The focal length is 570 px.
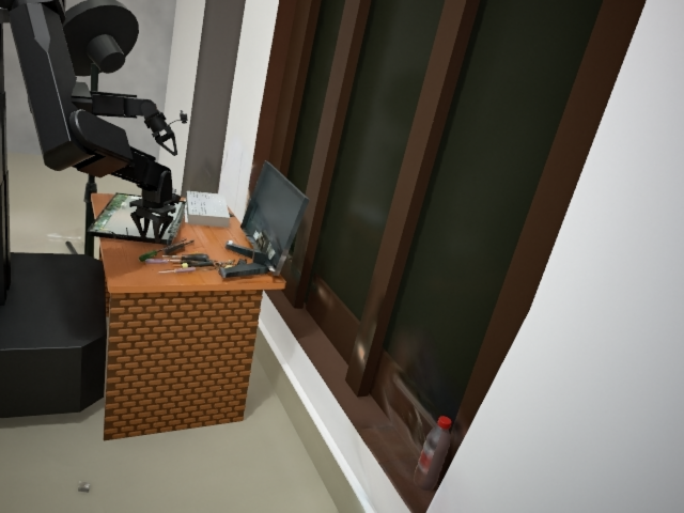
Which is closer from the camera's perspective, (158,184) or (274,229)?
(158,184)

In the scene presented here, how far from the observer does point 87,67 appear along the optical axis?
2109 millimetres

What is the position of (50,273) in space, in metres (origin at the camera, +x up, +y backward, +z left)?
(-0.053, -1.825, 0.931)

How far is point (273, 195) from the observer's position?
5.619 ft

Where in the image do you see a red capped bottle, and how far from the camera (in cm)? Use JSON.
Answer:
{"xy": [441, 436], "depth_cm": 124.8}

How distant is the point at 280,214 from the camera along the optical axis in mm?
1631

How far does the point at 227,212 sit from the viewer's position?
191.1 cm

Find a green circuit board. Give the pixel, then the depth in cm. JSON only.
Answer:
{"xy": [110, 207], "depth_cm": 178.9}

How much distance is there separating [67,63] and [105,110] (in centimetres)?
72.5

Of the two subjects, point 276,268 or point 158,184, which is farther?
point 276,268

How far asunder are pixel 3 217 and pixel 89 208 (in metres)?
0.733

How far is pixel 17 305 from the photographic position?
1616 millimetres

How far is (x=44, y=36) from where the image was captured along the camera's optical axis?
1158mm

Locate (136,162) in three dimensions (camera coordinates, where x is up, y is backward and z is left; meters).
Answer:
(0.219, -1.339, 0.482)

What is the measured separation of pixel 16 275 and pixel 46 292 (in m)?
0.146

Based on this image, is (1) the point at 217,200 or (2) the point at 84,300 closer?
(2) the point at 84,300

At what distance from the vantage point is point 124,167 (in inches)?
51.41

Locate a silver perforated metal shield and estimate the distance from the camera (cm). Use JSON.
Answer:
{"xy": [198, 211], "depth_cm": 186.8}

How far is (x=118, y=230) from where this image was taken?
1640 mm

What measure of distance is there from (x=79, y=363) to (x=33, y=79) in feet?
2.425
